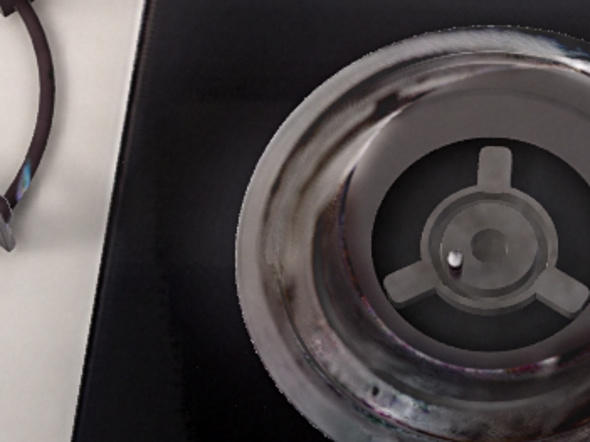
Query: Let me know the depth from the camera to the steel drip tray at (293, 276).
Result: 79.1cm
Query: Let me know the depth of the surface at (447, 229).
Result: 79.2cm
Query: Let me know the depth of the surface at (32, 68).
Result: 85.6cm
